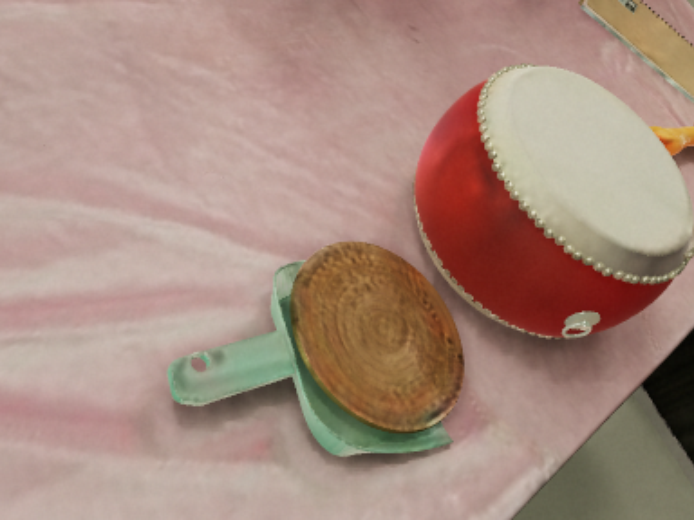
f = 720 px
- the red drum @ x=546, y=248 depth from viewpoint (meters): 0.531
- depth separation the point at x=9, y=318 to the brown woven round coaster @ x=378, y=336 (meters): 0.110
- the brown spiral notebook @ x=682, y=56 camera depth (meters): 1.107
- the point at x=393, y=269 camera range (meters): 0.582
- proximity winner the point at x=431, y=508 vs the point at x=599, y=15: point at x=431, y=508
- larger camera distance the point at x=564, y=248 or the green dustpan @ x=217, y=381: point at x=564, y=248
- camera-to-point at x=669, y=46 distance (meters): 1.106
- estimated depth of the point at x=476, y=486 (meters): 0.527
